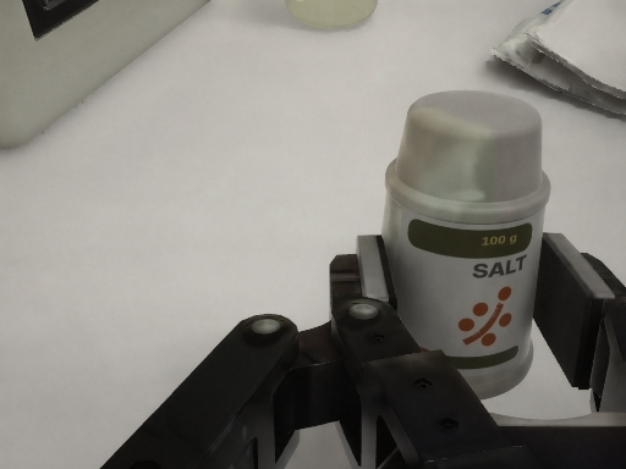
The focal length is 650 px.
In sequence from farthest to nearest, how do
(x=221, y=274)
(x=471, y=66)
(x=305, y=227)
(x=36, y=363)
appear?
(x=471, y=66) > (x=305, y=227) > (x=221, y=274) > (x=36, y=363)

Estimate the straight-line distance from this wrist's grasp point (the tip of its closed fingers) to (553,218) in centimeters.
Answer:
15.8

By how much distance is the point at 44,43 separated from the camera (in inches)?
13.48

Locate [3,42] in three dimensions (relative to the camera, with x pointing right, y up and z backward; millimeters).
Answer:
(-152, 94, -317)

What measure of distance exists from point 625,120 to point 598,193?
2.92 inches

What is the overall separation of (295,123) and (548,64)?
159 millimetres

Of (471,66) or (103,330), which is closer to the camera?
(103,330)

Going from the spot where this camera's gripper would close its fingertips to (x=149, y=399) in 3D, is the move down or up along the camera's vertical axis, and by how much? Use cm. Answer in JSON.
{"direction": "down", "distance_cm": 5.1}

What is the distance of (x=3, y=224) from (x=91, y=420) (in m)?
0.123

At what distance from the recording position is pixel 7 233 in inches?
11.75

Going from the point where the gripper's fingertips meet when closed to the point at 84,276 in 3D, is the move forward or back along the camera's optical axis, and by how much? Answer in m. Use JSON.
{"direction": "forward", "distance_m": 0.110}

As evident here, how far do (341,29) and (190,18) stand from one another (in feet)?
0.359

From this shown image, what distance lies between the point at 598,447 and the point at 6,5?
325 millimetres

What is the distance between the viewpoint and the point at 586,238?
295 mm

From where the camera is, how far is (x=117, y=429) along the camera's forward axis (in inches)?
8.86

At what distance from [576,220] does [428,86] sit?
134 mm

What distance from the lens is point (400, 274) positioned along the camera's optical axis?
0.151 metres

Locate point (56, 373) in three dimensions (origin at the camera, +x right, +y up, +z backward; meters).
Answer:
(-0.096, -0.052, -0.242)

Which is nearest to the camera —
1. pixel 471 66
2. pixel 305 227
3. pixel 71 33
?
pixel 305 227

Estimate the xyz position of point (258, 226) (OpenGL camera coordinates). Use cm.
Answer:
(-2.5, 0.4, -30.1)

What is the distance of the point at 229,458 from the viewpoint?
9.4 centimetres

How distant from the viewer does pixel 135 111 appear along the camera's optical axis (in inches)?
14.71

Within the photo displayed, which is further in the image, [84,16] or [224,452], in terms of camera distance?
[84,16]

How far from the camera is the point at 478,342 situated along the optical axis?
0.494ft

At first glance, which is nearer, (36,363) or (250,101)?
(36,363)

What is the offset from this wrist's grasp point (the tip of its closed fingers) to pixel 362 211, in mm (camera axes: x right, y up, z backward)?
(-12, 20, -140)

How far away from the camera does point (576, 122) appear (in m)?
0.364
